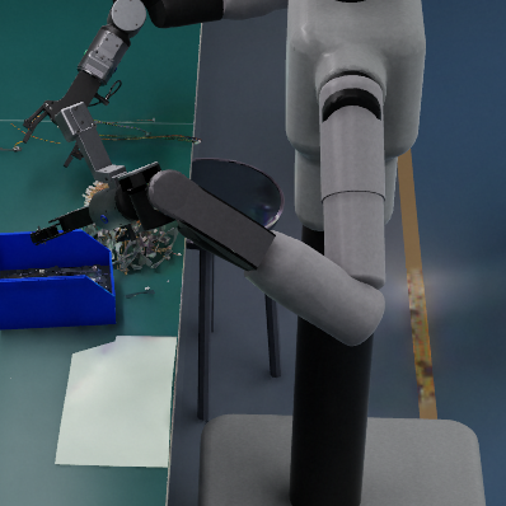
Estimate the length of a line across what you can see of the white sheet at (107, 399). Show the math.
Actual size ≈ 15.6 cm
Opposite edges: (65, 397), (170, 404)
Apparent size = √((170 - 65)² + (404 - 397)²) = 105 px
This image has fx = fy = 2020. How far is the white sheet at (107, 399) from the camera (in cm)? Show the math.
Depth = focal length × actual size / apparent size = 2020 × 15.6 / 105 = 300.1 cm
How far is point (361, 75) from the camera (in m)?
2.870
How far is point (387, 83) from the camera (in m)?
2.949
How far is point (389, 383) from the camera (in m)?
4.292
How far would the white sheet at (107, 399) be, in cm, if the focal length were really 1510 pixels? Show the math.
Depth = focal length × actual size / apparent size = 1510 × 15.6 / 105 = 224.3 cm
